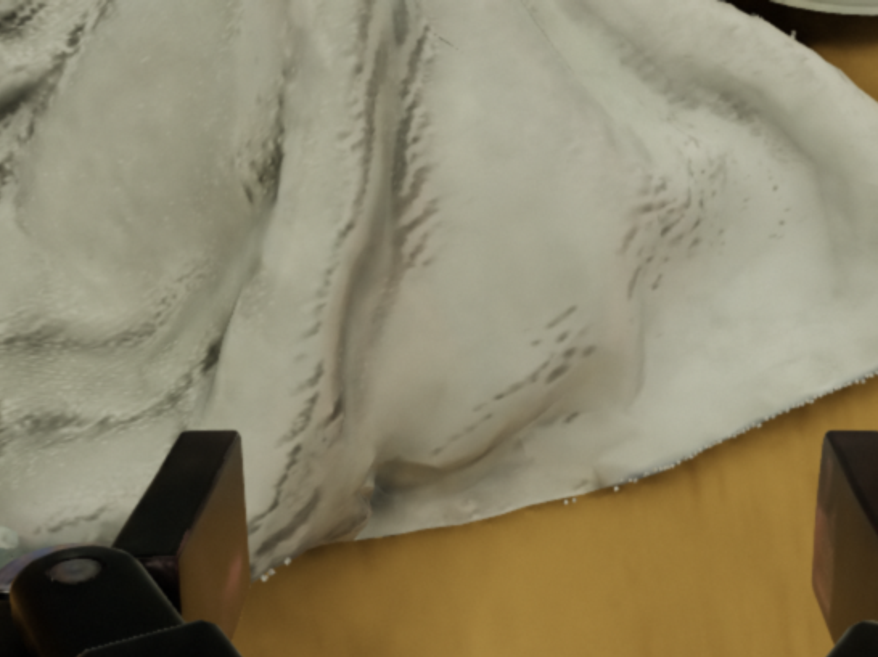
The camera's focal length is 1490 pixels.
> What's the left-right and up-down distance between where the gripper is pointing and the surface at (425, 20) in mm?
Slide 20mm left and 47mm up.
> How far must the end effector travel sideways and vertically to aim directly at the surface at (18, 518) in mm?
Move 101mm left and 46mm down to align with the surface at (18, 518).
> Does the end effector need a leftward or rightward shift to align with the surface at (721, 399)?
Right, as far as I can tell.
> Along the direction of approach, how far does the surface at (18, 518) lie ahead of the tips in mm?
About 93mm.
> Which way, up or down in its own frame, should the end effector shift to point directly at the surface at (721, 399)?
To aim directly at the surface at (721, 399), the end effector must shift, in its own frame, down.
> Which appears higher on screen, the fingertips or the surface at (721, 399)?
The surface at (721, 399) is higher in the photo.
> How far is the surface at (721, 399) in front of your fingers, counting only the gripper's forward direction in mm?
Close to 151mm.
